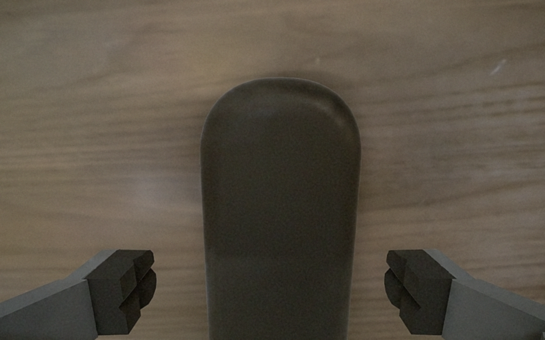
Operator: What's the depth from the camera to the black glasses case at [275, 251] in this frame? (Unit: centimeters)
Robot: About 9.2 cm.
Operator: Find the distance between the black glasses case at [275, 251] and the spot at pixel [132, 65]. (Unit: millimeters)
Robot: Estimated: 107 mm.
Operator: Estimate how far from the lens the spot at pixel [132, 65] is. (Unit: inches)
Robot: Maybe 4.5 in.
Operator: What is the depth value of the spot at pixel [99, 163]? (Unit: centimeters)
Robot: I'd estimate 12.3 cm.
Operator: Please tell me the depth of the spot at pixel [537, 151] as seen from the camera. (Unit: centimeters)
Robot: Roughly 11.9 cm.
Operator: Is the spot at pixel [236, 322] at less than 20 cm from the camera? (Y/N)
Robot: Y.
